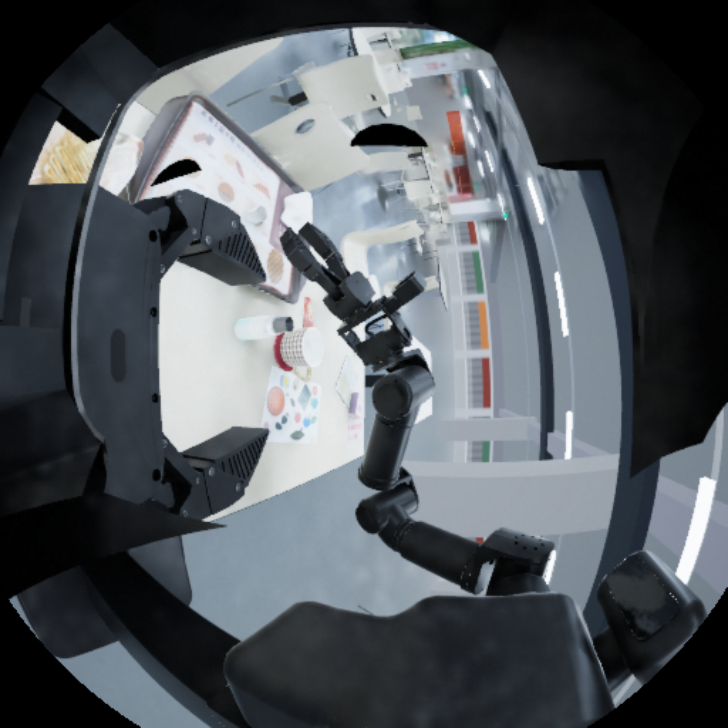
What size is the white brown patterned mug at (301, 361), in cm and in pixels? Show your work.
Actual span ≈ 10.5 cm
Endpoints: (301, 328), (301, 380)
Apparent span = 380 - 328 = 52 px
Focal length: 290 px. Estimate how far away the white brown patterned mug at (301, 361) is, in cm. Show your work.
Distance = focal length × actual span / apparent span = 290 × 10.5 / 52 = 58.6 cm
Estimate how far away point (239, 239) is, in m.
0.142
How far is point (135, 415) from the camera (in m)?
0.060
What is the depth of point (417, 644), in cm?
17.9
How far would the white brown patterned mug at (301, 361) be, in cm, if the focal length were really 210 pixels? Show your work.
Distance = focal length × actual span / apparent span = 210 × 10.5 / 52 = 42.4 cm
